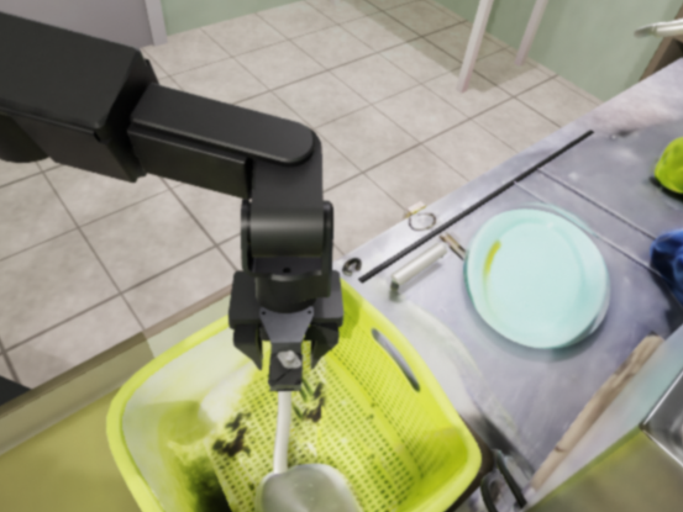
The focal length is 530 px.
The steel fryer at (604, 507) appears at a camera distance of 32.6 centimeters.
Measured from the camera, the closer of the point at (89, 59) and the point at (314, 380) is the point at (89, 59).
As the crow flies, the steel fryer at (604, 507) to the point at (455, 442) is 19.0 centimeters.
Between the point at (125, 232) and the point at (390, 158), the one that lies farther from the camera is the point at (390, 158).
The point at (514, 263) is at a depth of 75.2 centimeters.
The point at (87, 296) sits 166.8 centimeters from the camera.
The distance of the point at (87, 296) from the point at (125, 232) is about 26.6 centimeters.
